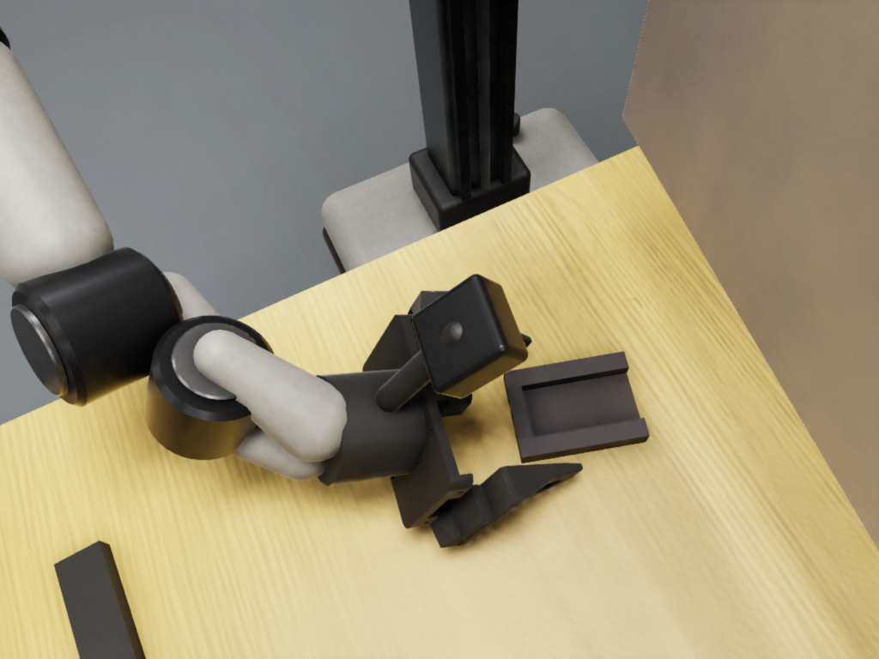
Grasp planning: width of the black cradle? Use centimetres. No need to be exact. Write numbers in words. Eight centimetres
